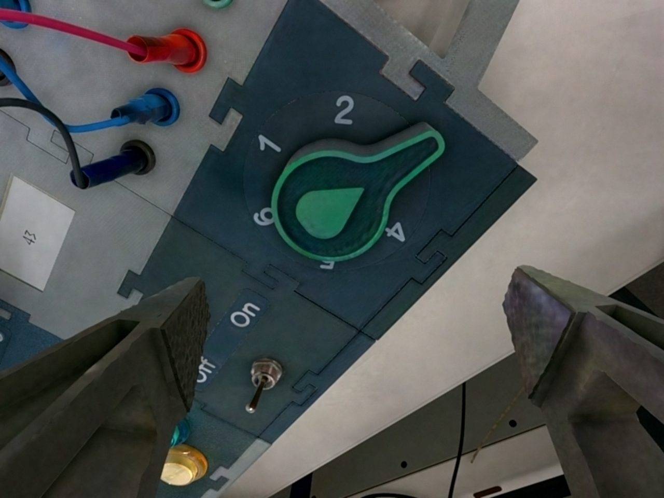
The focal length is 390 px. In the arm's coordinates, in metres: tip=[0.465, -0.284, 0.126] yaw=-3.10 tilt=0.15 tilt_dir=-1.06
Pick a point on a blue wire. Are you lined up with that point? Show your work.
Blue wire: pixel (17, 81)
Spot straight below the gripper: (359, 205)
Error right in the picture ≈ -0.088 m
Error up in the picture ≈ 0.042 m
Picture right, in the arm's axes = (cos(yaw), sin(yaw)) = (cos(-3.10), sin(-3.10)) = (-0.999, -0.042)
Picture up, in the arm's axes = (-sin(yaw), cos(yaw)) = (0.042, -0.999)
Move = error right × picture right + error up × picture up = -0.088 × (-0.999, -0.042) + 0.042 × (0.042, -0.999) = (0.090, -0.038) m
Target = tip + move = (0.465, -0.284) + (0.090, -0.038) = (0.555, -0.322) m
Distance to move = √(0.090² + (-0.038)²) = 0.098 m
Lined up (within 0.02 m)? 0.098 ≥ 0.02, so no
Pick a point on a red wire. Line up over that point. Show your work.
Red wire: pixel (27, 17)
Spot straight below the gripper: (359, 205)
Error right in the picture ≈ -0.074 m
Error up in the picture ≈ 0.055 m
Picture right, in the arm's axes = (cos(yaw), sin(yaw)) = (cos(-3.10), sin(-3.10)) = (-0.999, -0.042)
Picture up, in the arm's axes = (-sin(yaw), cos(yaw)) = (0.042, -0.999)
Move = error right × picture right + error up × picture up = -0.074 × (-0.999, -0.042) + 0.055 × (0.042, -0.999) = (0.076, -0.052) m
Target = tip + move = (0.465, -0.284) + (0.076, -0.052) = (0.541, -0.336) m
Distance to move = √(0.076² + (-0.052)²) = 0.092 m
Lined up already (within 0.02 m)? 0.092 ≥ 0.02, so no
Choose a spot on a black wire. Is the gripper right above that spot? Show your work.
Black wire: pixel (72, 153)
Spot straight below the gripper: (359, 205)
Error right in the picture ≈ -0.088 m
Error up in the picture ≈ 0.021 m
Picture right, in the arm's axes = (cos(yaw), sin(yaw)) = (cos(-3.10), sin(-3.10)) = (-0.999, -0.042)
Picture up, in the arm's axes = (-sin(yaw), cos(yaw)) = (0.042, -0.999)
Move = error right × picture right + error up × picture up = -0.088 × (-0.999, -0.042) + 0.021 × (0.042, -0.999) = (0.089, -0.017) m
Target = tip + move = (0.465, -0.284) + (0.089, -0.017) = (0.554, -0.301) m
Distance to move = √(0.089² + (-0.017)²) = 0.091 m
Lined up (within 0.02 m)? 0.091 ≥ 0.02, so no
